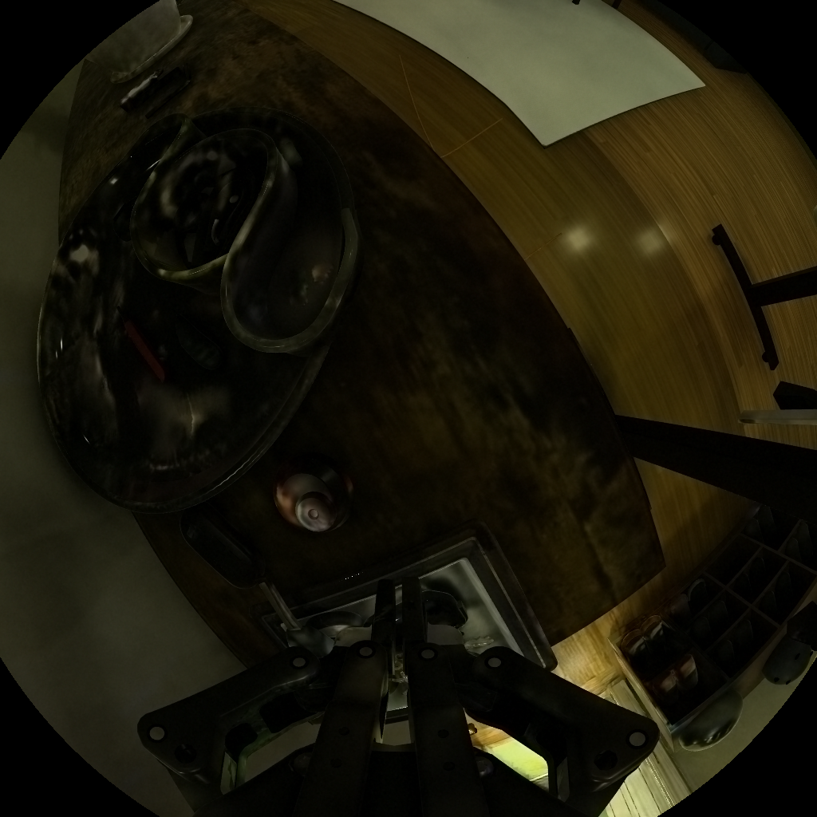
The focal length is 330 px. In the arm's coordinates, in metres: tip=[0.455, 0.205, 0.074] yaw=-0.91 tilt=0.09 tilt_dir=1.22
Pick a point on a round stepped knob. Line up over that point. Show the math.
Round stepped knob: pixel (325, 489)
Where the gripper would land: (406, 553)
Gap right in the image: about -0.041 m
Gap up in the image: about 0.033 m
Image right, in the arm's axes = (cos(yaw), sin(yaw)) = (cos(-0.91), sin(-0.91)) = (0.614, -0.790)
Image up, in the arm's axes = (-sin(yaw), cos(yaw)) = (0.790, 0.614)
Move = gap right * image right + gap up * image up = -0.041 * (0.614, -0.790) + 0.033 * (0.790, 0.614) = (0.001, 0.053) m
Target = tip + move = (0.455, 0.205) + (0.001, 0.053) = (0.456, 0.258) m
Length of the move = sqrt(0.001^2 + 0.053^2) = 0.053 m
Already lined up (within 0.02 m)? 0.053 >= 0.02, so no
